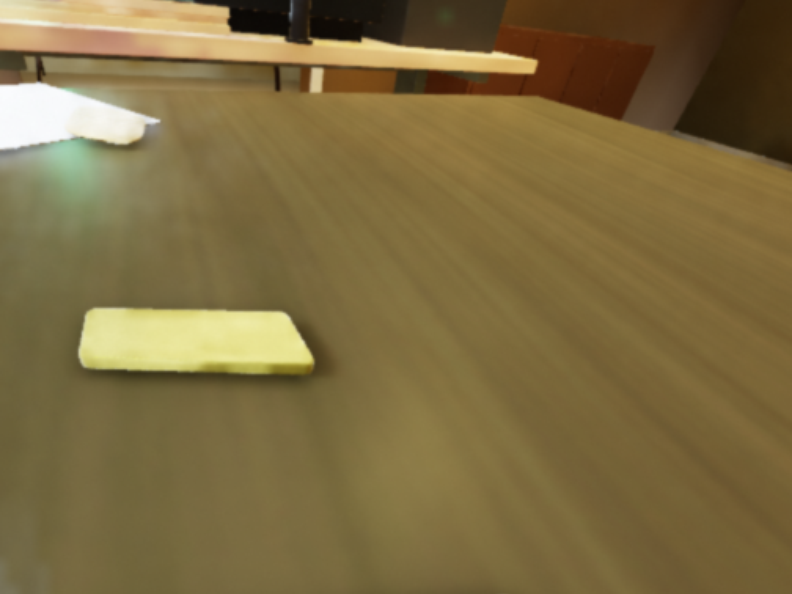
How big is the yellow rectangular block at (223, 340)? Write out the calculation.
Real size ≈ 8.7 cm
Edges: (81, 337), (304, 343)
Apparent size = √((304 − 81)² + (343 − 337)²) = 223 px
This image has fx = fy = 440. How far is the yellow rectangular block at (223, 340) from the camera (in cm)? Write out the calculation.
Distance = focal length × real size / apparent size = 440 × 8.7 / 223 = 17.2 cm
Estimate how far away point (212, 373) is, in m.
0.174
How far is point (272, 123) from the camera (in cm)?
47.7
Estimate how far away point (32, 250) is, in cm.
22.6
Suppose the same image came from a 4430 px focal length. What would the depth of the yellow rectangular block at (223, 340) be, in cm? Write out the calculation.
Distance = focal length × real size / apparent size = 4430 × 8.7 / 223 = 172.8 cm
